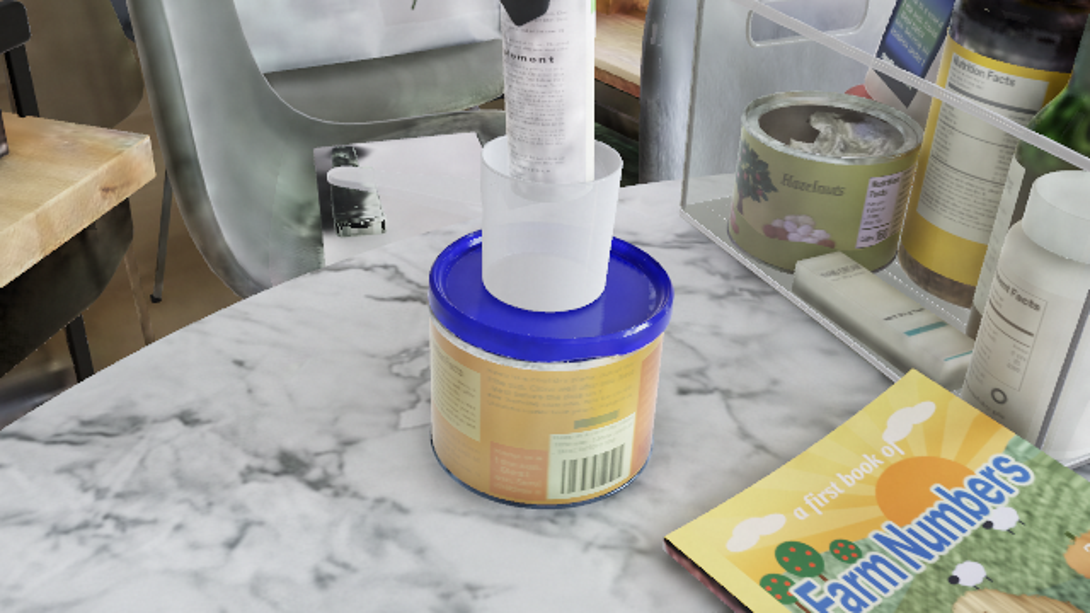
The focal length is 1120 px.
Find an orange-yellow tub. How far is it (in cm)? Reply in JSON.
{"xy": [528, 416], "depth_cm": 37.4}
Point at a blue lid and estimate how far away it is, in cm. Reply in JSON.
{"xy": [627, 300], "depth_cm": 39.1}
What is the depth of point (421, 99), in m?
1.530
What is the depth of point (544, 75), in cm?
34.2
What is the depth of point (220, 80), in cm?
121.9
